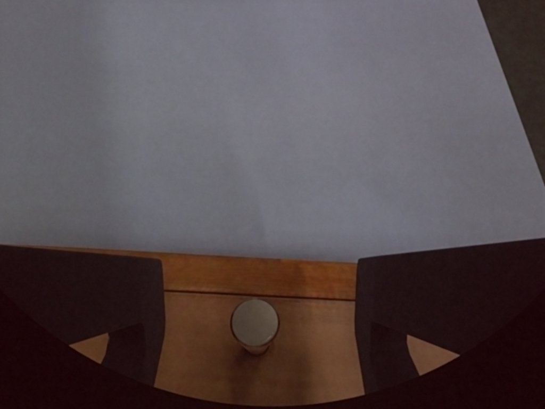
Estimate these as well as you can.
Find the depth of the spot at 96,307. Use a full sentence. From where the picture was taken, the spot at 96,307 is about 0.062 m away.
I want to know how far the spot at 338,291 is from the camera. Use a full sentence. The depth of the spot at 338,291 is 0.124 m.
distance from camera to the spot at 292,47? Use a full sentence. The spot at 292,47 has a depth from the camera of 0.169 m.
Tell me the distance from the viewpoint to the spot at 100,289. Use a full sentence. The range from the camera to the spot at 100,289 is 0.063 m.
